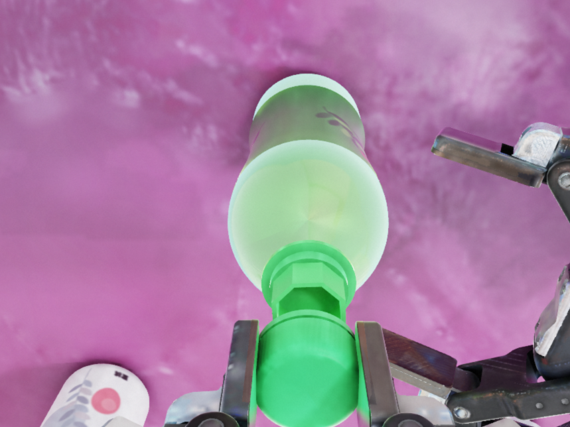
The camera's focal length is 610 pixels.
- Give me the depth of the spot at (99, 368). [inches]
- 17.5 inches
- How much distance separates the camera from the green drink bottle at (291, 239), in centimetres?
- 20.7 centimetres
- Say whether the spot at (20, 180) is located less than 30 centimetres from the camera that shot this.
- no
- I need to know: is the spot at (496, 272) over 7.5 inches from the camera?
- yes
